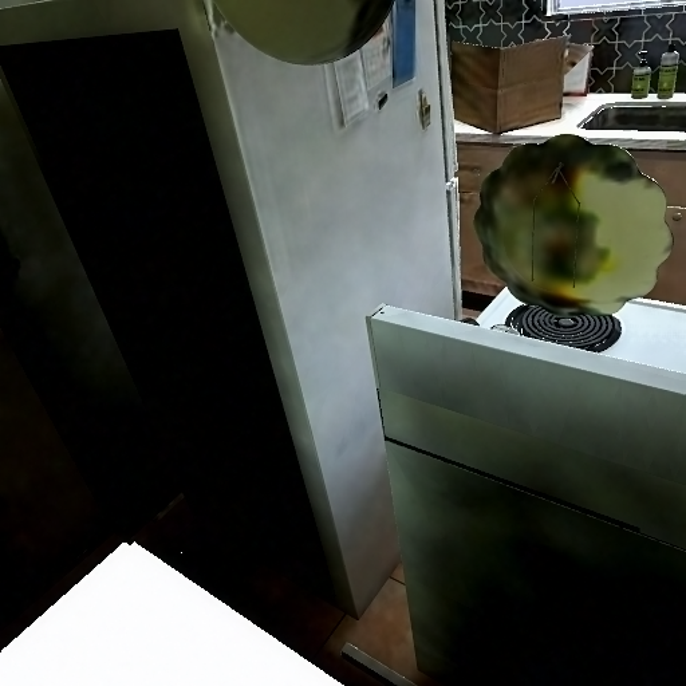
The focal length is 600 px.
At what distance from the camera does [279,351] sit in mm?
1265

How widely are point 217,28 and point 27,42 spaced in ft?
1.773

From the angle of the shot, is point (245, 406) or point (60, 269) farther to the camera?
point (60, 269)

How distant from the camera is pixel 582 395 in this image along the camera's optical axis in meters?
0.858

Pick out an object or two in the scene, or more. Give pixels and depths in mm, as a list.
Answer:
- patterned decorative plate (602, 200): 620 mm
- refrigerator door (452, 227): 1690 mm

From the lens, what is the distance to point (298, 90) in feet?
3.582

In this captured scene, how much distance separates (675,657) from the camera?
3.338 ft

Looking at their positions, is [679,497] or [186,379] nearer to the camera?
[679,497]

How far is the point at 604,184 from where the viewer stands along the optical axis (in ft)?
2.022

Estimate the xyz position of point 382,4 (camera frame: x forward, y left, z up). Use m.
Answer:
(0.755, -0.049, 0.423)

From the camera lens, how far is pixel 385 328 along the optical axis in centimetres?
102.7

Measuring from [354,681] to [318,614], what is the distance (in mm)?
232

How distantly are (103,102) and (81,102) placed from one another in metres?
0.079

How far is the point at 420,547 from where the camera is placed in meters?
1.310

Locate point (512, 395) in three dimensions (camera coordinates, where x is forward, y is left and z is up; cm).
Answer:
(93.6, -26.3, -8.2)

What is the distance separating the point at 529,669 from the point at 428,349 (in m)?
0.806

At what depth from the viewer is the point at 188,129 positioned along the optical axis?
1057 millimetres

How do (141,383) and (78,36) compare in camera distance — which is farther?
(141,383)
